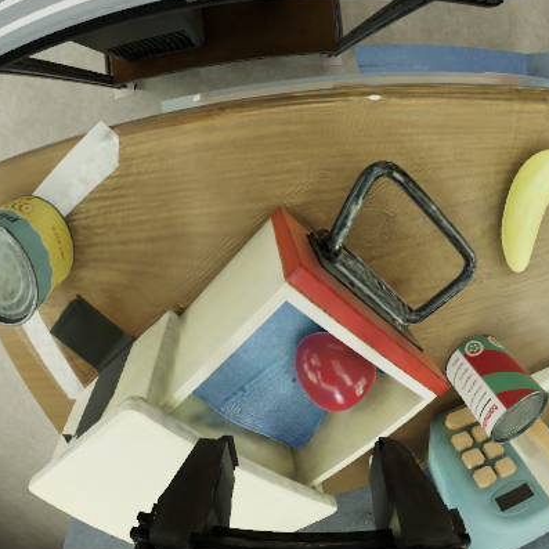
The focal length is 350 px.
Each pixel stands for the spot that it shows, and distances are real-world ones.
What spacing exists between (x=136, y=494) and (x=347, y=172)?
22.8 cm

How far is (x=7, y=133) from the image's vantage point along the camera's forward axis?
727mm

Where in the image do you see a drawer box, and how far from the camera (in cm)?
[119,412], 13.7 cm

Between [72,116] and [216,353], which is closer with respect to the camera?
[216,353]

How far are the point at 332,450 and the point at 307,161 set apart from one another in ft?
0.573

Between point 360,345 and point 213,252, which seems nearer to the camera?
point 360,345

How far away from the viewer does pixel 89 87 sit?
709 mm

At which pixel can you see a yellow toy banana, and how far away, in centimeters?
(534, 190), 18.4 centimeters

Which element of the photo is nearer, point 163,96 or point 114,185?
point 114,185

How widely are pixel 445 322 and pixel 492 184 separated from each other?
0.115 meters

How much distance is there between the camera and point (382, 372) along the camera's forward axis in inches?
8.08

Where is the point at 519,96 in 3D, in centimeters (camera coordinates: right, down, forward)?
(17.0, -12.3, 18.1)

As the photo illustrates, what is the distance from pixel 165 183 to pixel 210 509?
6.60 inches

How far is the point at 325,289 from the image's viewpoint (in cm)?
13.4

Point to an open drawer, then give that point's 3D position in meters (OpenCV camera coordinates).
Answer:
[309, 280], at (0.013, 0.002, 0.132)

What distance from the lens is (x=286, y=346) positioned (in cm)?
20.0

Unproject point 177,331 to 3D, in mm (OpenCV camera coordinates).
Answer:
(-61, 36, 213)

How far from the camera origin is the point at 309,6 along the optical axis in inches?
21.12

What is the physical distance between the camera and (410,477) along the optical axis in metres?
0.091

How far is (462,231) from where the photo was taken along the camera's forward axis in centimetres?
22.3
